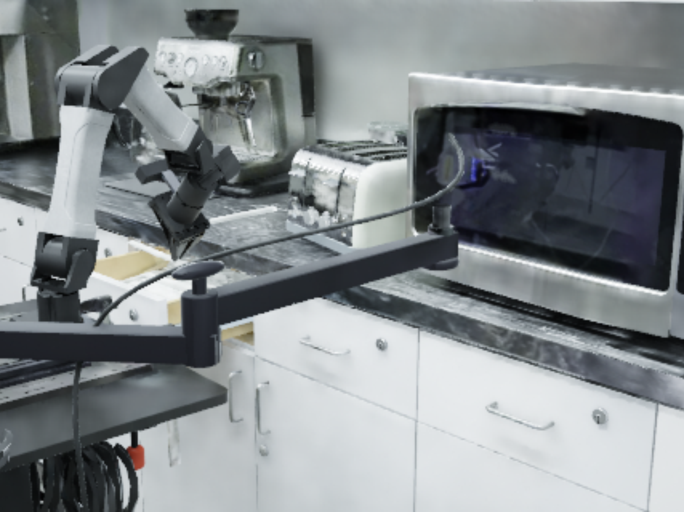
The depth of the silver espresso machine at <244, 88> is 242 cm.
The depth of the spot at pixel <8, 268> is 258 cm.
The depth of the spot at pixel <479, 282> is 153 cm.
The depth of the spot at pixel <204, 261> is 77 cm.
The depth of the spot at pixel <258, 477> is 196 cm.
